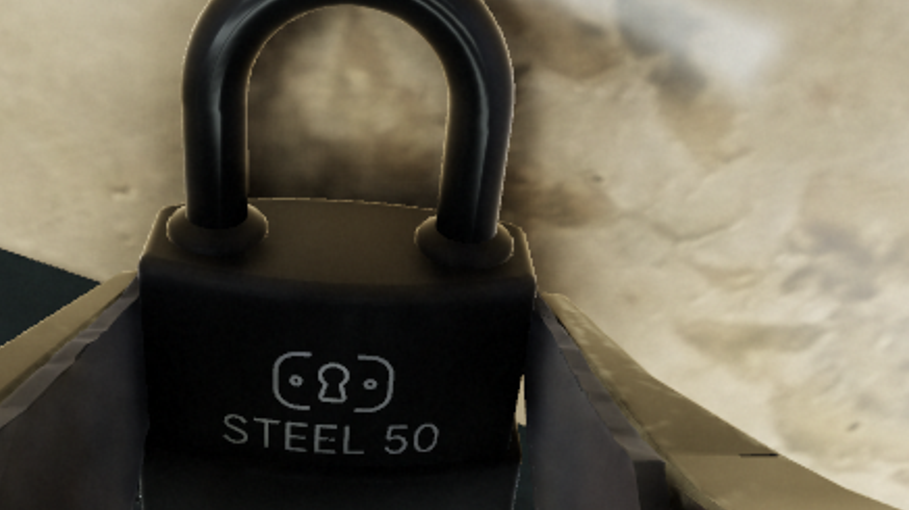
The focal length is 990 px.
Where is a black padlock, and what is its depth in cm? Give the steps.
Position in the image: (362, 429)
Edges: (144, 247), (527, 247)
Size in pixels = 527 − 144 = 383 px
Physical size ≈ 5.2 cm
Distance from the camera = focal length × physical size / size in pixels = 990 × 5.2 / 383 = 13.4 cm
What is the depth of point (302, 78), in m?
0.140
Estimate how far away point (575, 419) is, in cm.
11.1
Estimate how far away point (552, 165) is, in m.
0.146
